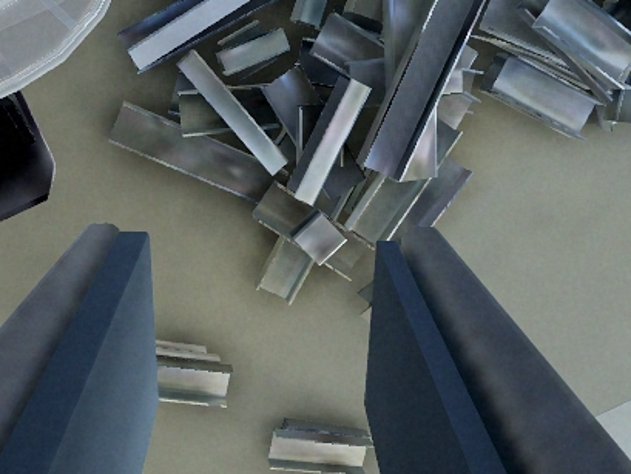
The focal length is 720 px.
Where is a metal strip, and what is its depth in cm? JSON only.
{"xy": [418, 102], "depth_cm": 19.8}
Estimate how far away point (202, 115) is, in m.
0.21
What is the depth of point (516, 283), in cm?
25.6
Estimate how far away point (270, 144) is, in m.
0.20
